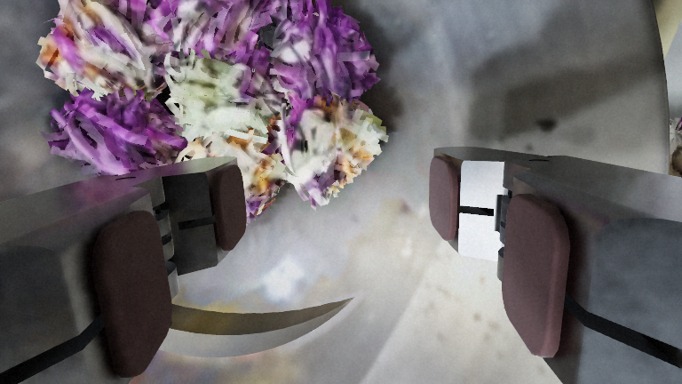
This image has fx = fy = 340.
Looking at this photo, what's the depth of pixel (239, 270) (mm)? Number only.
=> 258
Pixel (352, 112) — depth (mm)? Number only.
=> 205
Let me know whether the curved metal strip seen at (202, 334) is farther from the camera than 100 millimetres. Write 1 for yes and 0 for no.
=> 1
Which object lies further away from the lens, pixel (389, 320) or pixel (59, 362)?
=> pixel (389, 320)
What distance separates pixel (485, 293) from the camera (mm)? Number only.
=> 203
